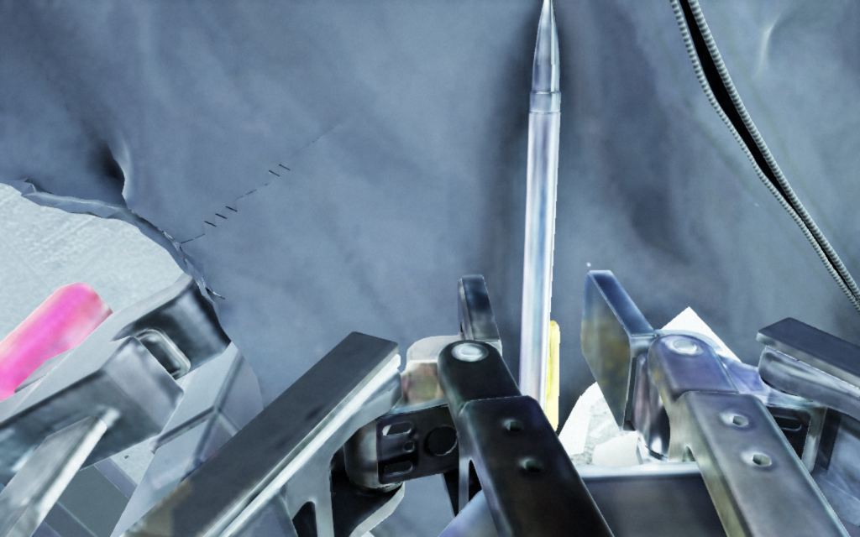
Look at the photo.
- the writing utensil near (538, 198) along-axis offset from fingertips: 18 mm
- pixel (859, 64) L/R of the jaws: right
- left or right from the fingertips to pixel (165, 139): left
- range to pixel (269, 188) from gripper tips: 79 mm
- TCP approach offset of pixel (165, 139): 27 mm
